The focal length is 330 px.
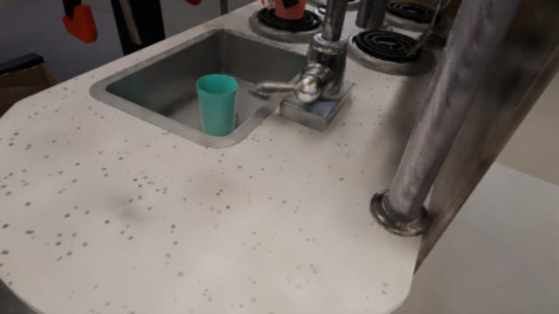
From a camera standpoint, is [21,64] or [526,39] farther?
[21,64]

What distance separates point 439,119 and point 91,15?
550 millimetres

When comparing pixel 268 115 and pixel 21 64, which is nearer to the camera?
pixel 268 115

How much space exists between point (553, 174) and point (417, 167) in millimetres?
1377

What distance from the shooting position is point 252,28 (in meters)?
0.52

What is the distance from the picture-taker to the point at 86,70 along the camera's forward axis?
4.858 ft

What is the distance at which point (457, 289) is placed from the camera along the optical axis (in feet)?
2.74

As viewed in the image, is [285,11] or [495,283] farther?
[495,283]

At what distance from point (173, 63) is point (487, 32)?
0.37 m

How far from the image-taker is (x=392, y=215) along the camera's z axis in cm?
24.6

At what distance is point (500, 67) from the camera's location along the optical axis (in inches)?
8.63

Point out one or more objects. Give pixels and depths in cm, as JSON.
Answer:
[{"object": "tap lever", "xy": [270, 89], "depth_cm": 31.9}, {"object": "teal green cup", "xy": [224, 109], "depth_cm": 38.6}, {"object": "faucet", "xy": [335, 28], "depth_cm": 30.6}]

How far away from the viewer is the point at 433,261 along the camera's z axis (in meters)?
0.89

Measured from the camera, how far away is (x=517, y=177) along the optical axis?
119.5 centimetres

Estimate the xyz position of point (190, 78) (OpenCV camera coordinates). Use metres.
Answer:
(-0.128, -0.113, 0.477)

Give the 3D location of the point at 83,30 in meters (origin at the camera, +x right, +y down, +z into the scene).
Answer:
(-0.312, -0.201, 0.527)

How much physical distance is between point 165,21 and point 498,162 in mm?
1904

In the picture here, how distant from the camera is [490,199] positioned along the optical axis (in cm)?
109.5
